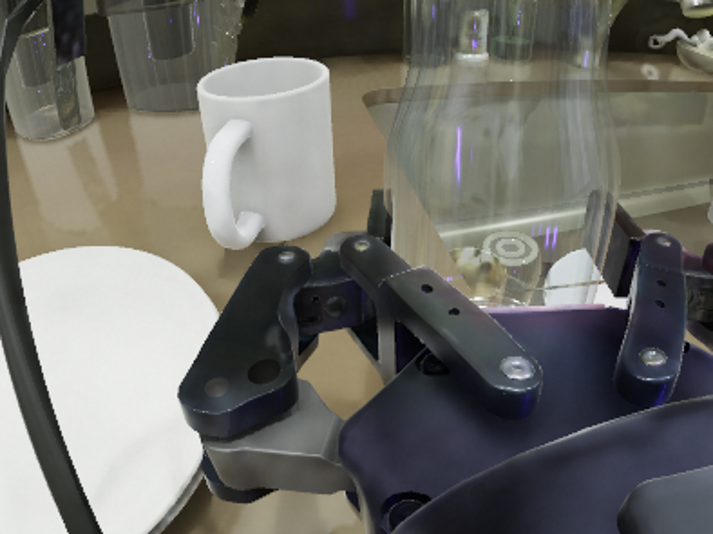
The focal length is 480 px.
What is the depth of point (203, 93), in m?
0.25
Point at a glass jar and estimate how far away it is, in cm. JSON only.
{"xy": [485, 100], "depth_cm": 10.9}
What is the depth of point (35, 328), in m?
0.20
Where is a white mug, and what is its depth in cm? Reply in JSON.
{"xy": [288, 167], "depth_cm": 27.2}
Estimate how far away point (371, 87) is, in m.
0.54
